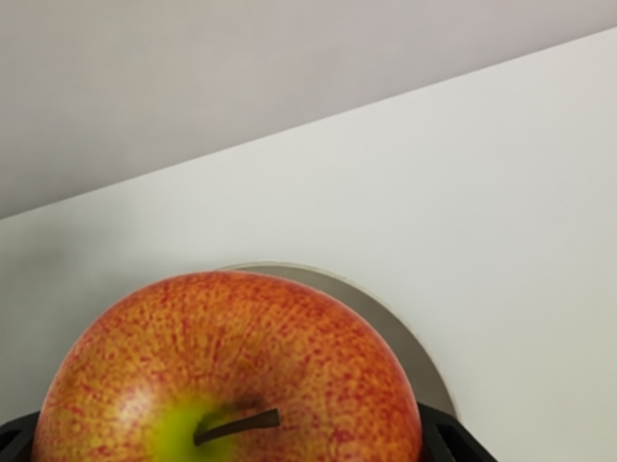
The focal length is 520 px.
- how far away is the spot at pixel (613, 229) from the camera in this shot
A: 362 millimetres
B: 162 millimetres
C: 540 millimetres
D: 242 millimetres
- D: 242 millimetres
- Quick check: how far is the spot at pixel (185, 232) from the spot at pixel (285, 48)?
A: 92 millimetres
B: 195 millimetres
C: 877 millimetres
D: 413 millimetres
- A: 92 millimetres
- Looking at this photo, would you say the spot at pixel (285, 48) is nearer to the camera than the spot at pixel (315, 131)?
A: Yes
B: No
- A: Yes
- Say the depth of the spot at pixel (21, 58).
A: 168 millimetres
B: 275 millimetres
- A: 168 millimetres
